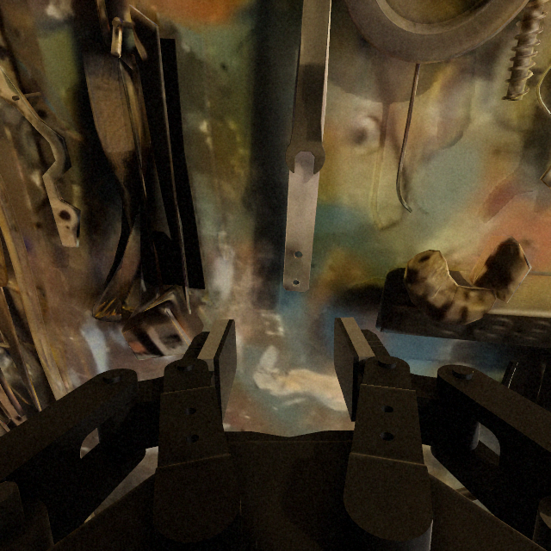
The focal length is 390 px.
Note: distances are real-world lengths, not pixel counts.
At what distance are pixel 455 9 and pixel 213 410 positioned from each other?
258mm

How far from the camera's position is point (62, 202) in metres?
0.310

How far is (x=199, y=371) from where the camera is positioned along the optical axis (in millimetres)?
108

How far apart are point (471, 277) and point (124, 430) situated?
26.9cm

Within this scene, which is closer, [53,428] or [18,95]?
[53,428]

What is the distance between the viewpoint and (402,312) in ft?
0.976

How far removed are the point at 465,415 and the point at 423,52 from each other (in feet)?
0.725

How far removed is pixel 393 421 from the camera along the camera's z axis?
7.7 centimetres

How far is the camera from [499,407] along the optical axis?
0.292ft

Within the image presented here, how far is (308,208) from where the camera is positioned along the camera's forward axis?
0.291 m

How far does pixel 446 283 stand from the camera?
0.892 ft

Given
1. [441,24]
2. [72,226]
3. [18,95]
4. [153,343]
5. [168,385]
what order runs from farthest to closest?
1. [153,343]
2. [72,226]
3. [18,95]
4. [441,24]
5. [168,385]

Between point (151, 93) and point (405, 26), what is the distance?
0.166 metres

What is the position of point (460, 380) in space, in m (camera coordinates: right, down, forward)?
(0.047, 0.027, 0.101)

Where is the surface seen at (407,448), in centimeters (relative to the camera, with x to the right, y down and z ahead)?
(2.3, 3.0, 6.9)

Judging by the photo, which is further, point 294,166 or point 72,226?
point 72,226

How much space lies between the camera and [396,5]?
0.229 meters
